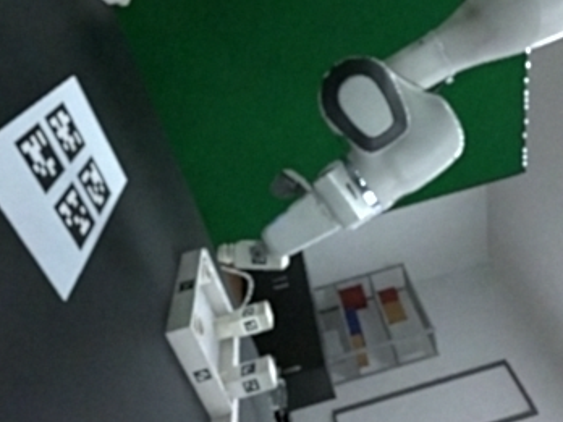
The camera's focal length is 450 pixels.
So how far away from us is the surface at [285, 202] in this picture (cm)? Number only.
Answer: 116.5
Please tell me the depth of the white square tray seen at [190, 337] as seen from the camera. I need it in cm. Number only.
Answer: 56.2
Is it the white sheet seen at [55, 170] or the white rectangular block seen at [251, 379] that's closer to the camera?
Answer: white sheet
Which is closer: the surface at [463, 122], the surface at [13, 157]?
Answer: surface at [13, 157]
